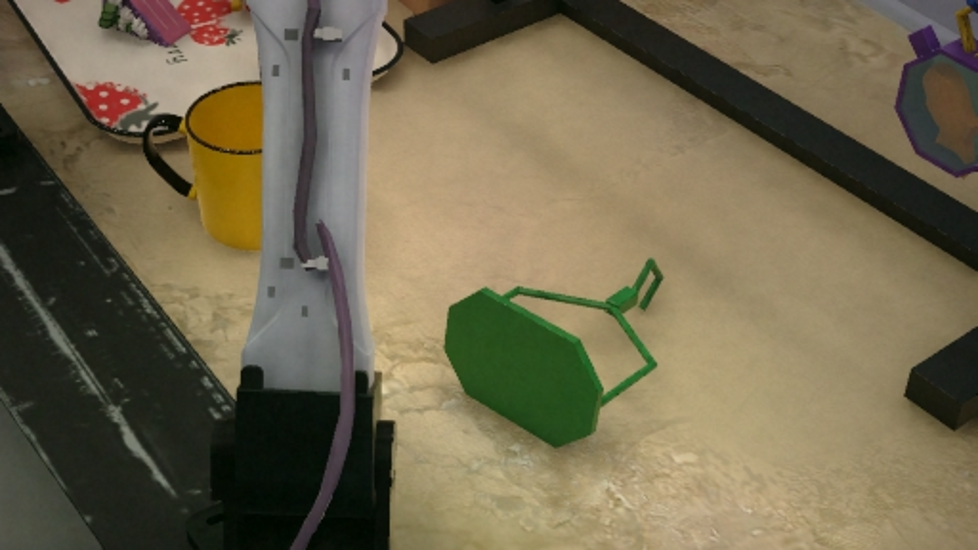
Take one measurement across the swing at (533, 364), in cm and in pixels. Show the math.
Actual size ≈ 11.9 cm
Endpoints: (458, 378), (645, 345)
Apparent size = √((645 − 458)² + (378 − 345)²) = 190 px
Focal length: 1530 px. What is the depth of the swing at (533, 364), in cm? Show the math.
Depth = focal length × actual size ÷ apparent size = 1530 × 11.9 ÷ 190 = 95.8 cm
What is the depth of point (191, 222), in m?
1.102
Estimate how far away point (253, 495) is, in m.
0.721
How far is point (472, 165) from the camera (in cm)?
116.4
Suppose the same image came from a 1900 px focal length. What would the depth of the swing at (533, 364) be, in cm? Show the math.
Depth = focal length × actual size ÷ apparent size = 1900 × 11.9 ÷ 190 = 119.0 cm
